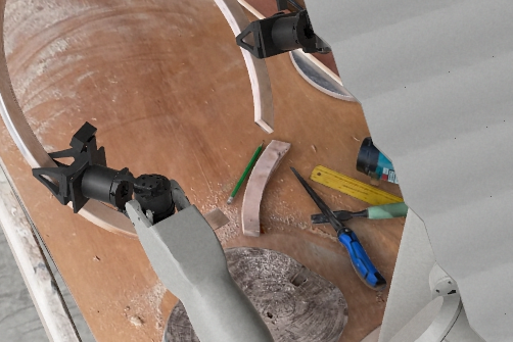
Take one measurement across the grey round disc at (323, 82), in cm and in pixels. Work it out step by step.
Real size ≈ 13.9 cm
Opposite edges: (290, 55), (345, 100)
Apparent size = √((345 − 290)² + (100 − 55)²) = 71 px
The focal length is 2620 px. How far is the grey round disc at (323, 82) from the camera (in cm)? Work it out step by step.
Distance = focal length × real size / apparent size = 2620 × 13.9 / 71 = 512.9 cm
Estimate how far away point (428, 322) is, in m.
3.818
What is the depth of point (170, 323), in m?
4.474
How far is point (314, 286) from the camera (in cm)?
454.0
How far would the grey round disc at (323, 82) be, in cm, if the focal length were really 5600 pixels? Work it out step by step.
Distance = focal length × real size / apparent size = 5600 × 13.9 / 71 = 1096.3 cm
